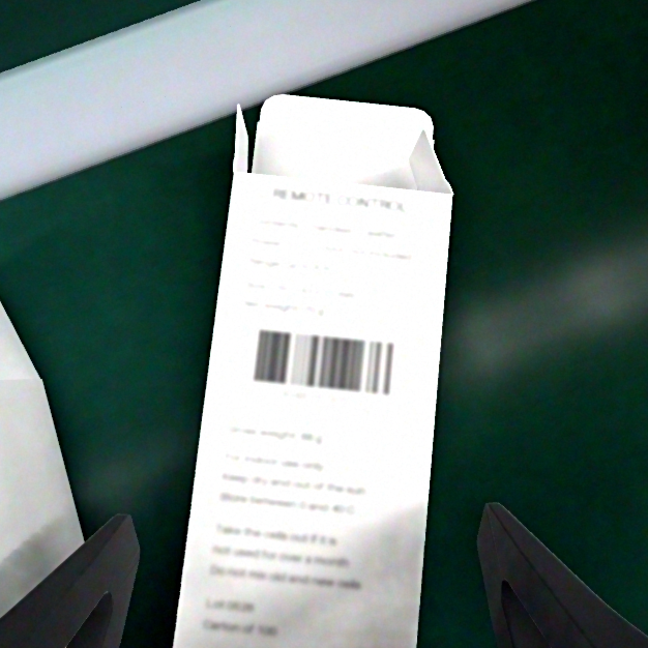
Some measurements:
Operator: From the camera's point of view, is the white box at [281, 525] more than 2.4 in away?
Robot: yes
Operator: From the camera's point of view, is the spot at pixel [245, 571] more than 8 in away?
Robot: no
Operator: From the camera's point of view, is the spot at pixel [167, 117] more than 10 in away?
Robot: no
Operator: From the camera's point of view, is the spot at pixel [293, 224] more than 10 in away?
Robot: no
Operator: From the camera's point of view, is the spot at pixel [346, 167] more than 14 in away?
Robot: no
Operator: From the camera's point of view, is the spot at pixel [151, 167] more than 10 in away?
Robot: no
